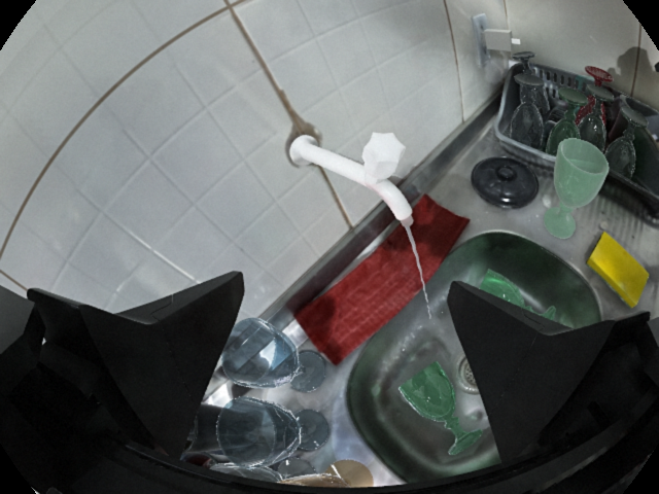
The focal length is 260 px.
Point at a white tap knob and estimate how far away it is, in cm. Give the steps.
Location: (381, 156)
Opposite edges: (364, 146), (398, 163)
Span in pixels = sqrt((398 - 364)^2 + (163 - 146)^2) = 38 px
Physical span: about 2.6 cm
Depth = focal length * physical span / span in pixels = 260 * 2.6 / 38 = 17.8 cm
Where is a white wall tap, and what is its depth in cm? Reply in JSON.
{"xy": [355, 171], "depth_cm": 22.9}
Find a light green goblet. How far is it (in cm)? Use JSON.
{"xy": [590, 167], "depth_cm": 24.1}
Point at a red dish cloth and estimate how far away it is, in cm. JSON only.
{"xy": [363, 295], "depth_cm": 41.5}
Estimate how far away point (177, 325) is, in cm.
6.0
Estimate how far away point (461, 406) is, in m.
0.364
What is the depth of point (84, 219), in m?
0.177
